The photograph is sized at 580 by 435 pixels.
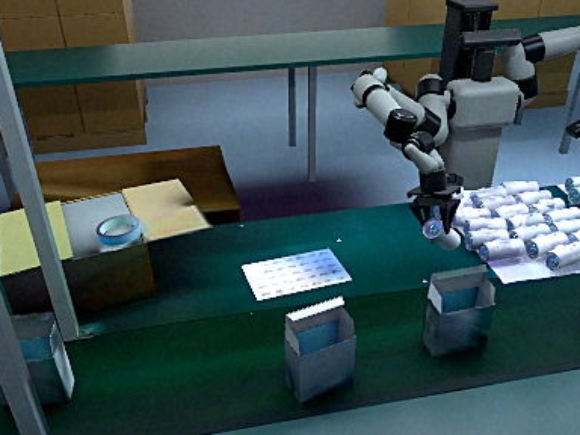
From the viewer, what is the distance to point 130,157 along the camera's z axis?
1897mm

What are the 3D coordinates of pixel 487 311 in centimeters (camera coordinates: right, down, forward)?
(37.2, 18.0, 105.1)

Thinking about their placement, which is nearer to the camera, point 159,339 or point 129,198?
point 159,339

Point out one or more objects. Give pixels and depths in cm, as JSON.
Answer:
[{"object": "upright carton", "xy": [458, 325], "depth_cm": 105.0}, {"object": "cardboard box", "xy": [157, 201], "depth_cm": 133.9}]

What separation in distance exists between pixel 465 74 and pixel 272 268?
3.013 ft

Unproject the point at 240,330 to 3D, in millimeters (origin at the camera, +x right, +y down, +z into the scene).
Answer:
(-104, 238, 1163)

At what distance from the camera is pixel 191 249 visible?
143.0 cm

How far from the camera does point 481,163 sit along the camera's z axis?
178.4 centimetres

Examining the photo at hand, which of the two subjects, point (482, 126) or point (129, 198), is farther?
point (482, 126)

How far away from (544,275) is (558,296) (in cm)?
7.7

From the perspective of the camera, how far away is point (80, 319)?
3.926 feet

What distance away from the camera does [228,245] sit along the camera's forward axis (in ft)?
4.747

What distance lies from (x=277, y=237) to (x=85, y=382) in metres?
0.618

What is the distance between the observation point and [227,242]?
57.46 inches

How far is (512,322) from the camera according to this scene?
46.20 inches

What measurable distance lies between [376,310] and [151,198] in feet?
1.962

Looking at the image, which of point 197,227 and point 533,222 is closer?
point 197,227

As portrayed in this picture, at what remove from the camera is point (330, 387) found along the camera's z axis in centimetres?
100.3
